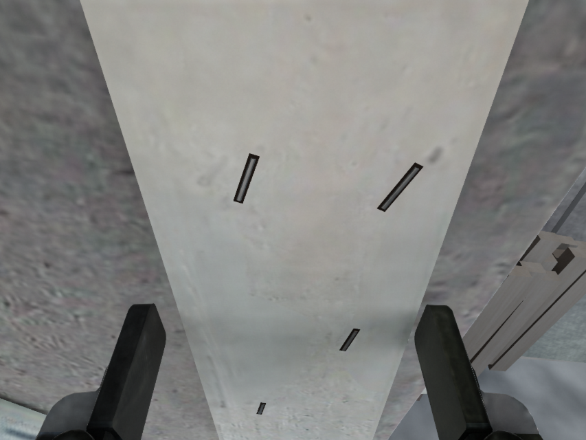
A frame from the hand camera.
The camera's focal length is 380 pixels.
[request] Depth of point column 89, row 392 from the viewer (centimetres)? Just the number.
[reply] 10
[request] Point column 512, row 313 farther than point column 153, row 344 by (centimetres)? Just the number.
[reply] 127
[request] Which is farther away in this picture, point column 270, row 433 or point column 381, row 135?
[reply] point column 270, row 433
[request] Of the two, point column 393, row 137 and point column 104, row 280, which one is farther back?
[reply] point column 104, row 280
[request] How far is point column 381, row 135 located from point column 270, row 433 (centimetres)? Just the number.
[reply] 16
